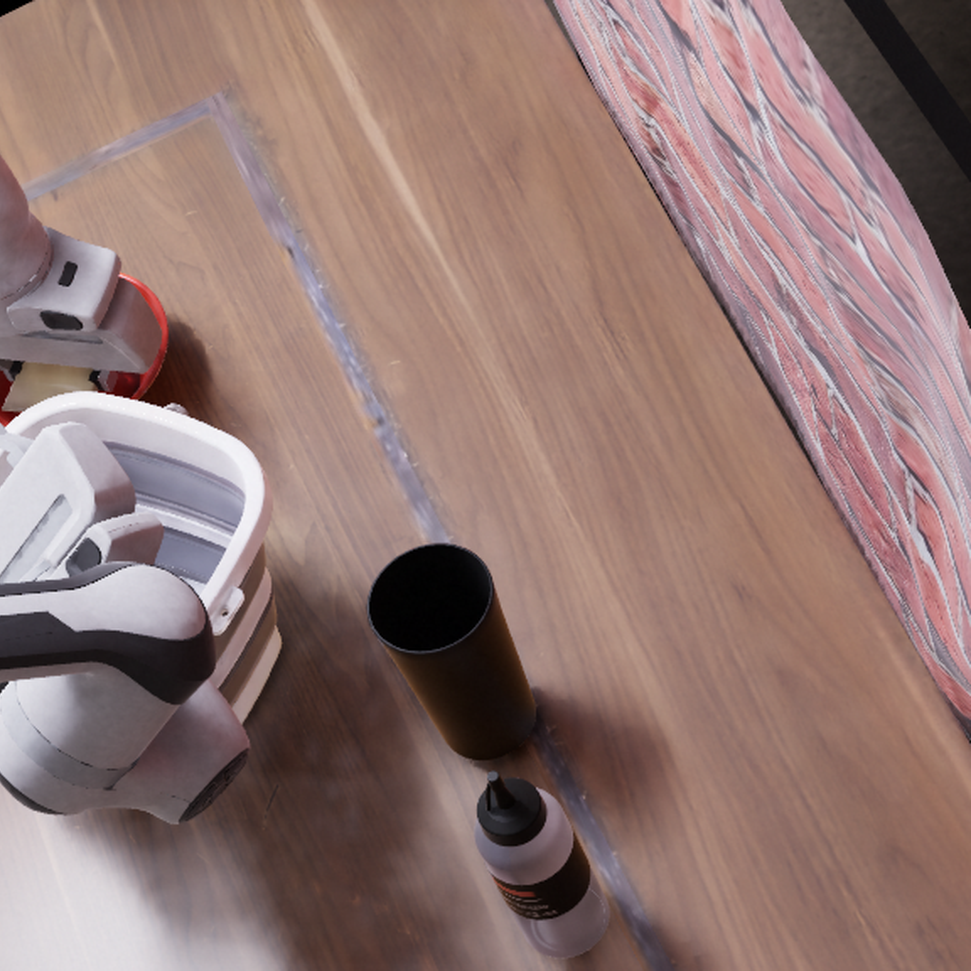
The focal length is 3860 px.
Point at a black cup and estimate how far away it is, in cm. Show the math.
Location: (481, 703)
Opposite edges: (401, 671), (510, 634)
Apparent size = √((510 - 401)² + (671 - 634)²) = 115 px
Real size ≈ 8.2 cm
Distance = focal length · real size / apparent size = 3860 · 8.2 / 115 = 275.2 cm
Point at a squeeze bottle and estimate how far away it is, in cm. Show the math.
Location: (560, 899)
Opposite edges: (504, 898), (586, 857)
Apparent size = √((586 - 504)² + (898 - 857)²) = 92 px
Real size ≈ 6.2 cm
Distance = focal length · real size / apparent size = 3860 · 6.2 / 92 = 260.1 cm
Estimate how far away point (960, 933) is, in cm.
257.9
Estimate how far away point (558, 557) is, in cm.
285.2
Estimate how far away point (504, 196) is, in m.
3.061
